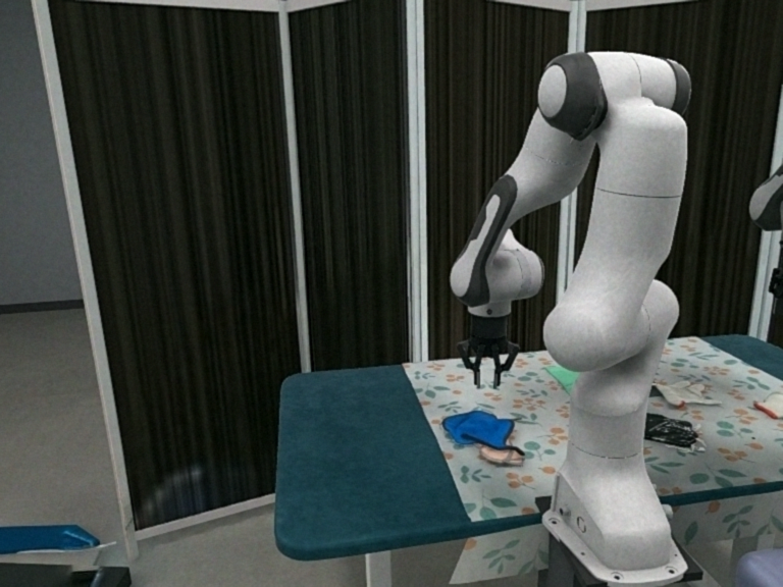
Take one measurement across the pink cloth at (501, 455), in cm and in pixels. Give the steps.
True size ≈ 8.8 cm
Edge pixels: (479, 451), (524, 460)
Size in the image = √((524 - 479)² + (460 - 451)²) = 46 px
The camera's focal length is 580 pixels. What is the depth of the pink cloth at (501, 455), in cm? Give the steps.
Distance from the camera = focal length · true size / size in the image = 580 · 8.8 / 46 = 111.0 cm
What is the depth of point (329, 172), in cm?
183.7
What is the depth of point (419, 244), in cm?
172.7
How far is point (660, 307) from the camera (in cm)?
83.9
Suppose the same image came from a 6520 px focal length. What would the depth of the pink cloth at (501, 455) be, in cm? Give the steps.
Distance from the camera = focal length · true size / size in the image = 6520 · 8.8 / 46 = 1247.3 cm
